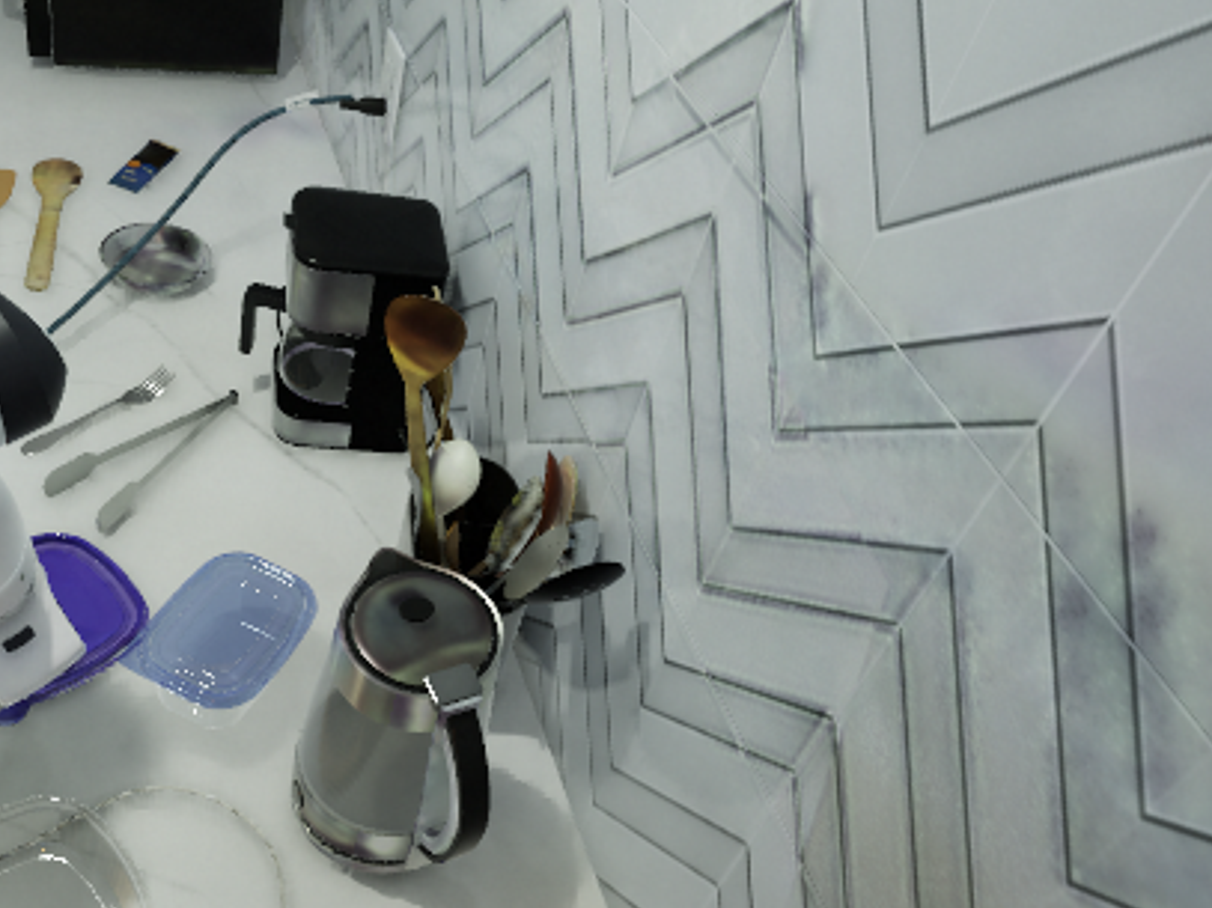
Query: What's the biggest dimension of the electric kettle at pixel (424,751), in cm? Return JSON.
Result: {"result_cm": 24.6}
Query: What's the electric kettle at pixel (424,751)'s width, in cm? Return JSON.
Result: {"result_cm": 13.8}
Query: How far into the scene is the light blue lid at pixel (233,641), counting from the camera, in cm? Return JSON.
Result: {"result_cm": 102.8}
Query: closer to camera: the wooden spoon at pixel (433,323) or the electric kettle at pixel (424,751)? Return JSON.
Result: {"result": "electric kettle"}
